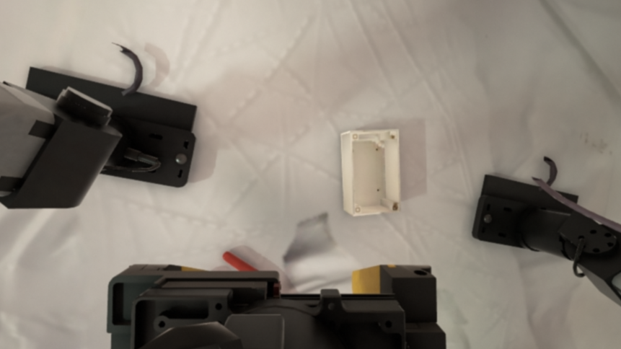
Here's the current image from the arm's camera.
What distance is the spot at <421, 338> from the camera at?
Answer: The camera is 12.1 centimeters from the spot at <421, 338>.
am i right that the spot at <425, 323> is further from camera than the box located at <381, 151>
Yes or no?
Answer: no
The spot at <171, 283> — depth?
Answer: It's about 10.8 centimeters away.
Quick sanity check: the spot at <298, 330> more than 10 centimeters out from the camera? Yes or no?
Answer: no
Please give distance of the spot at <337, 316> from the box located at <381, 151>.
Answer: Estimated: 32.6 centimeters.
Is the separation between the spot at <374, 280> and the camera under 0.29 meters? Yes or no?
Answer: yes
